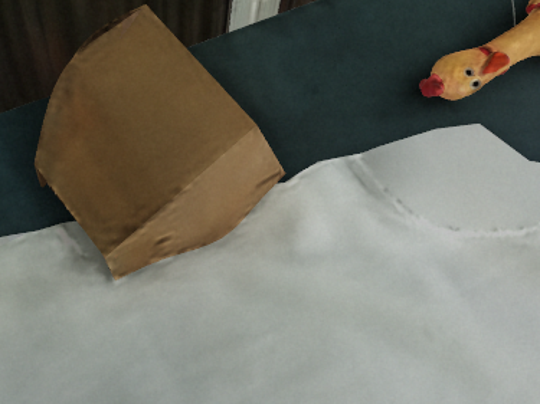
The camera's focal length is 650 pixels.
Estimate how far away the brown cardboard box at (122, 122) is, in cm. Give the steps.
Real span ≈ 15.6 cm
Endpoints: (72, 59), (216, 241)
Span in the image = √((216 - 72)² + (241 - 59)²) = 232 px
Distance from the camera = focal length × real span / span in the image = 650 × 15.6 / 232 = 43.7 cm
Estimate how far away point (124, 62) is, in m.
0.436
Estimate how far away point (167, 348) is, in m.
0.398
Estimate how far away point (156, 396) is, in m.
0.382
